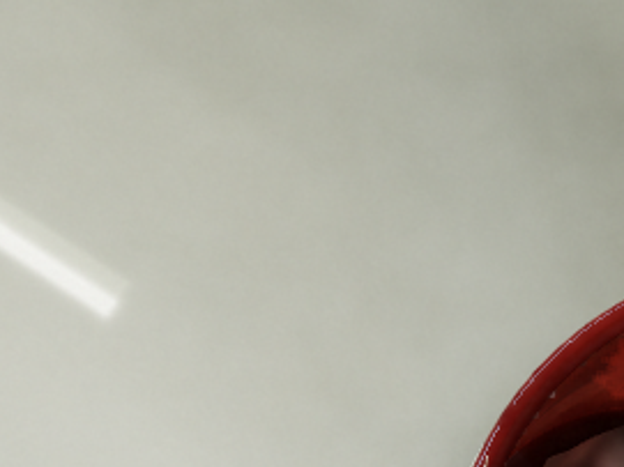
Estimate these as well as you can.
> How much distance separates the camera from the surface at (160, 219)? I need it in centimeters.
30.9
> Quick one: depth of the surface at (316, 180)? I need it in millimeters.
308
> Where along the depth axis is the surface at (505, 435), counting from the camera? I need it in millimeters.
180
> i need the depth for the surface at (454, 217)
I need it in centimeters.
30.5
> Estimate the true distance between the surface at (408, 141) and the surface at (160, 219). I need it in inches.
2.1
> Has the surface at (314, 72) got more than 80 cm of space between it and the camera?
no
